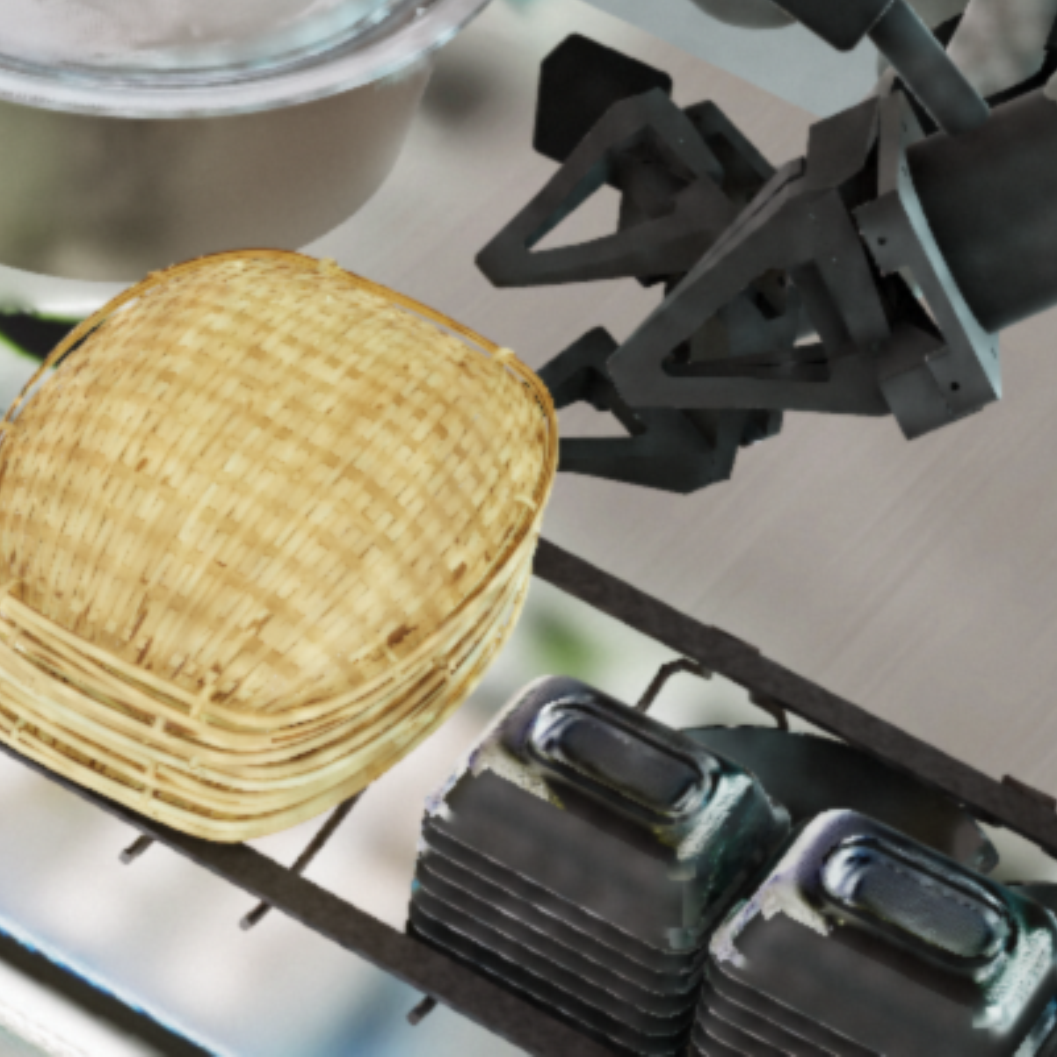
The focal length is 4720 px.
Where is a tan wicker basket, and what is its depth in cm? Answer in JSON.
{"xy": [343, 378], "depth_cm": 140.3}
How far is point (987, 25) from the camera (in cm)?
152.2
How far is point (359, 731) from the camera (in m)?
1.374
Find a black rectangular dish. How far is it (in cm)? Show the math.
Pixel: (639, 857)
Endpoints: (562, 898), (658, 719)
Apparent size = sqrt((658 - 562)^2 + (898 - 719)^2) = 203 px
Actual size: about 6.1 cm
Distance = focal length * actual size / apparent size = 4720 * 6.1 / 203 = 141.8 cm
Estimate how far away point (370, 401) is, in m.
1.396
